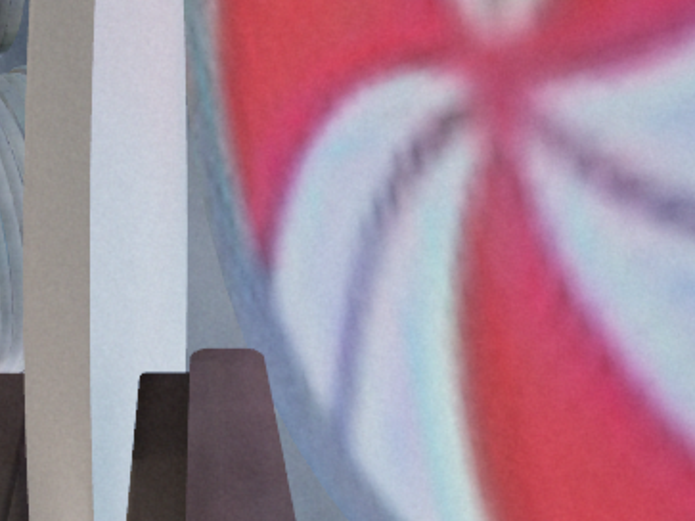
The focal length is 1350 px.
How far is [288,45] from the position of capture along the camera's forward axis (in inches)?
5.67

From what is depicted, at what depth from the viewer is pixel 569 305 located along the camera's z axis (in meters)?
0.114

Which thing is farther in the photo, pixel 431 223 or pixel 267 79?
pixel 267 79

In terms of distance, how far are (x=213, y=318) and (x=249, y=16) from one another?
0.729ft

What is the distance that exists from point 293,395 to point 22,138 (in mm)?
272

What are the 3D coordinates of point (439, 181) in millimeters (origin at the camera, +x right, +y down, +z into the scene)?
(8, -7, 126)

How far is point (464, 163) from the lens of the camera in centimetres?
12.2

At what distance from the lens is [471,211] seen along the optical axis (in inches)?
4.83

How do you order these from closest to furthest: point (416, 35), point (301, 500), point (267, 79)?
point (416, 35), point (267, 79), point (301, 500)

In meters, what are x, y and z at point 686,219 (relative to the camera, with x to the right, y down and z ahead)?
(0.024, -0.003, 0.101)

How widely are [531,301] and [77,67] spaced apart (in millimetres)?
59

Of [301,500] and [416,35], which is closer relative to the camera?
[416,35]

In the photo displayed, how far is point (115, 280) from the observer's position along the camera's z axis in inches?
3.20

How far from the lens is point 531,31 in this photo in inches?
4.38

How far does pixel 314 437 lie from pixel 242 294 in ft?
0.068

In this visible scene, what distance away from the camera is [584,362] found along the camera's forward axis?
11.4 cm

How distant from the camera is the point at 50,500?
0.070 metres

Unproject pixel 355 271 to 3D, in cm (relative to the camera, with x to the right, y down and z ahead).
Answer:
(0.1, 0.1, 14.2)

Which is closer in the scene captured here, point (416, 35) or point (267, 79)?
point (416, 35)

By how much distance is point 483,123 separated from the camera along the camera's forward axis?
119 millimetres

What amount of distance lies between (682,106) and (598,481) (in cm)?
3.4

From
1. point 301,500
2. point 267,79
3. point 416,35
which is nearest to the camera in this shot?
point 416,35
